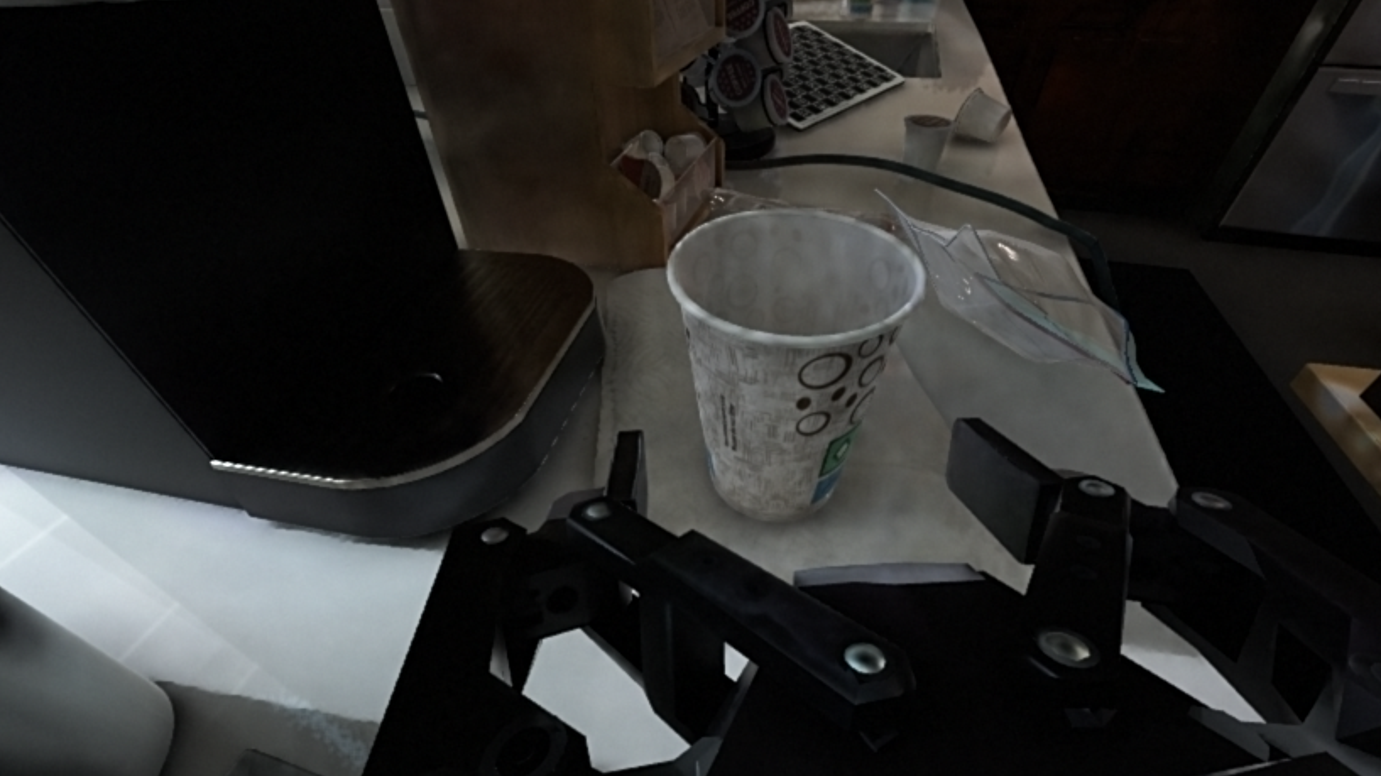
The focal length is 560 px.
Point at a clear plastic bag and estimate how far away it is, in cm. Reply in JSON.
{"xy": [1015, 316], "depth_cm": 26.6}
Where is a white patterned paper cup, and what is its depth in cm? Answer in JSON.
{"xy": [824, 315], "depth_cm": 24.6}
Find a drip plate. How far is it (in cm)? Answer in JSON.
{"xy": [450, 377], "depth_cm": 27.9}
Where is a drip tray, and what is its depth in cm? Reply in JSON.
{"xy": [322, 508], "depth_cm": 24.1}
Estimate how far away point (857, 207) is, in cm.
51.4
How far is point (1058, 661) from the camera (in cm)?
6.8
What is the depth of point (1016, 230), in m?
0.471
